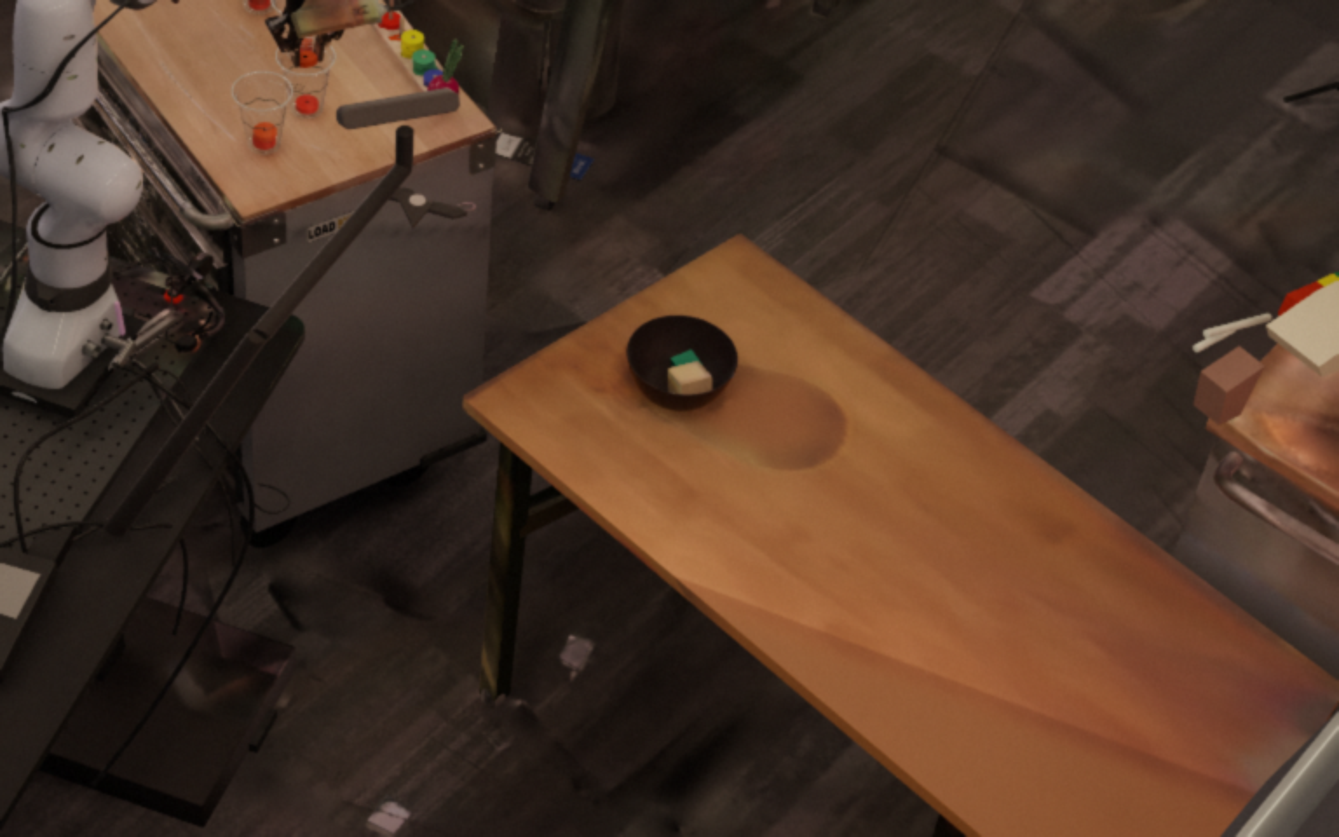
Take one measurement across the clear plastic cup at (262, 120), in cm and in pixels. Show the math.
Real span ≈ 12.9 cm
Edge pixels: (262, 71), (262, 155)
Apparent span = 155 - 71 = 84 px
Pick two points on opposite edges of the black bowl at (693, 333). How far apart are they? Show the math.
Real span ≈ 16.8 cm
Edge pixels: (627, 363), (737, 363)
Apparent span = 737 - 627 = 110 px
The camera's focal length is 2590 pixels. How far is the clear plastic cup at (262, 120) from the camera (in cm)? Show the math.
Depth = focal length × real span / apparent span = 2590 × 12.9 / 84 = 397.8 cm
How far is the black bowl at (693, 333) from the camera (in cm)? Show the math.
Depth = focal length × real span / apparent span = 2590 × 16.8 / 110 = 395.6 cm
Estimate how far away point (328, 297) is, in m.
4.172
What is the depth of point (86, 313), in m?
3.740
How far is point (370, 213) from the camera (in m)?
3.621
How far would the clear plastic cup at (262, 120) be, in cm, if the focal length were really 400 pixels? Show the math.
Depth = focal length × real span / apparent span = 400 × 12.9 / 84 = 61.4 cm
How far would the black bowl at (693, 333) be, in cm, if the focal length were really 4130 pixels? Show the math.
Depth = focal length × real span / apparent span = 4130 × 16.8 / 110 = 630.8 cm
